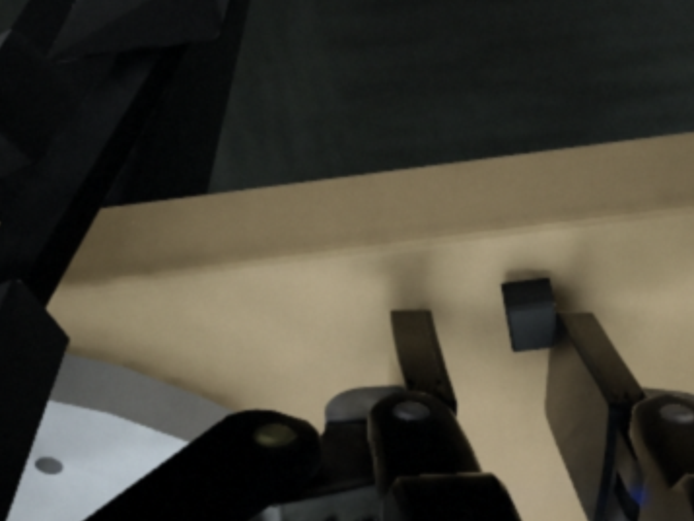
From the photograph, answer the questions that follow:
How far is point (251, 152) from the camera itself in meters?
1.065

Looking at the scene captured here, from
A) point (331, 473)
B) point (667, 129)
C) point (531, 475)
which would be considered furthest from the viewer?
point (667, 129)

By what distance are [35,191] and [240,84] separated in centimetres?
84.6

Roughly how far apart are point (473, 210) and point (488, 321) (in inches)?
0.87

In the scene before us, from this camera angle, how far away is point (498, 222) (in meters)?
0.164

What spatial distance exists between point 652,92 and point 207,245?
0.924m

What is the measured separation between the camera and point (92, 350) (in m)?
0.181

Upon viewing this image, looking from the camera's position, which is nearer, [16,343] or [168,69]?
[16,343]

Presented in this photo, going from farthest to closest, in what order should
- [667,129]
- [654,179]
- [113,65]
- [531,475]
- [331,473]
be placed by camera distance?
1. [667,129]
2. [113,65]
3. [531,475]
4. [654,179]
5. [331,473]

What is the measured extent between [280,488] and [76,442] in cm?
8.0

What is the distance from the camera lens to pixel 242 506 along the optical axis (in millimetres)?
107

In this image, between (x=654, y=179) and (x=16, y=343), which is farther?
(x=654, y=179)

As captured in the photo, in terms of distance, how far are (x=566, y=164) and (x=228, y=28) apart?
0.321m

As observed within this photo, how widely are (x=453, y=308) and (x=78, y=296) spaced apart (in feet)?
0.225

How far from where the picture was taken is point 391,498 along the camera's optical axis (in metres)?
0.102

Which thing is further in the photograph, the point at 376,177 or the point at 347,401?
the point at 376,177

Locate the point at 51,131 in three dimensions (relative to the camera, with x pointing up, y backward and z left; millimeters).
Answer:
(28, -208, 64)

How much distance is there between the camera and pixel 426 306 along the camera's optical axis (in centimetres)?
17.3

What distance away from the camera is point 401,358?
145 mm

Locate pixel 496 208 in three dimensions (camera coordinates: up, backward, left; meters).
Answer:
(0.009, -0.167, -0.027)

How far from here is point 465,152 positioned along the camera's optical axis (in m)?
1.059

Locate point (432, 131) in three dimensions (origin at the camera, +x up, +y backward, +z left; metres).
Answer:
(0.144, -1.042, -0.096)

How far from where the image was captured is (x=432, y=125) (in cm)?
103.7
